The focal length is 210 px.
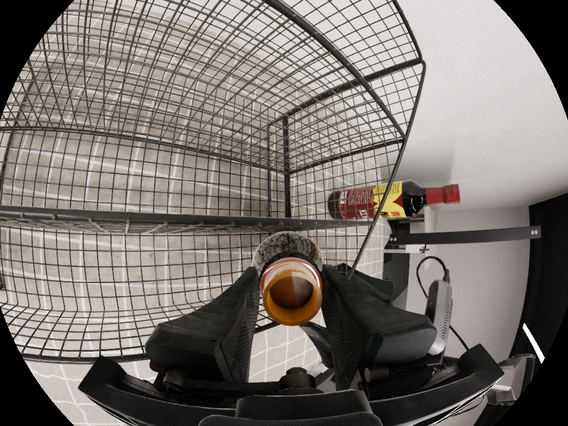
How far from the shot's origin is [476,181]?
3.272 ft

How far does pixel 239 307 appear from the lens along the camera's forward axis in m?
0.070

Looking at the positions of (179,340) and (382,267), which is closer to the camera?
(179,340)

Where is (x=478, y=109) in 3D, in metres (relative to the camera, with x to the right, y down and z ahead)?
(0.537, -0.285, 0.331)

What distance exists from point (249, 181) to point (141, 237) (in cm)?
15.4

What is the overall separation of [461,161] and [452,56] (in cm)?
75.0

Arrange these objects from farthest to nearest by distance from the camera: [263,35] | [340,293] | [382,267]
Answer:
[382,267] > [263,35] > [340,293]

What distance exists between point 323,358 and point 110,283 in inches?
9.08

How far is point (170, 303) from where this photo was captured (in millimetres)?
185

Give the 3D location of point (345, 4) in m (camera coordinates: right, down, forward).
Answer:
(0.088, -0.297, 0.176)

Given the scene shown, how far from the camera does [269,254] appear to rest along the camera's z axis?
11.9 centimetres

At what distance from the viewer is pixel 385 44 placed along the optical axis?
0.788ft

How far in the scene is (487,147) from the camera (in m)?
0.516

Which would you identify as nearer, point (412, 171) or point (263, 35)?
point (263, 35)

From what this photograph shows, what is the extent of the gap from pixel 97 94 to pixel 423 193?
17.99 inches

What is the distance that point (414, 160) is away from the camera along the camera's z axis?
79.4cm

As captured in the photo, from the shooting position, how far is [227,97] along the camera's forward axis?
0.251 meters
